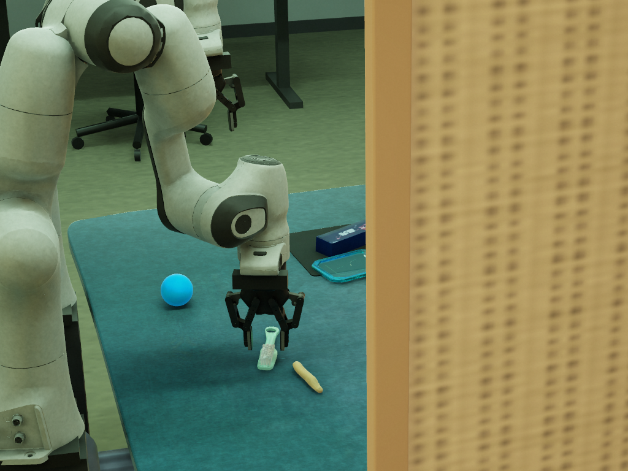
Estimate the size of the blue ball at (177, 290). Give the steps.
Real size ≈ 6.2 cm
Opposite edges: (160, 290), (193, 290)
Size in pixels = 193 − 160 = 33 px
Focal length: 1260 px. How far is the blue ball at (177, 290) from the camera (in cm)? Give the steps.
Depth = focal length × real size ÷ size in pixels = 1260 × 6.2 ÷ 33 = 236.7 cm
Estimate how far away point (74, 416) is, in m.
1.928
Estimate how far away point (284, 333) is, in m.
2.163
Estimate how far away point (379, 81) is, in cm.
87.3
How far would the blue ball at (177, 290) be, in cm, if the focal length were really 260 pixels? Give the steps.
Depth = focal length × real size ÷ size in pixels = 260 × 6.2 ÷ 33 = 48.8 cm
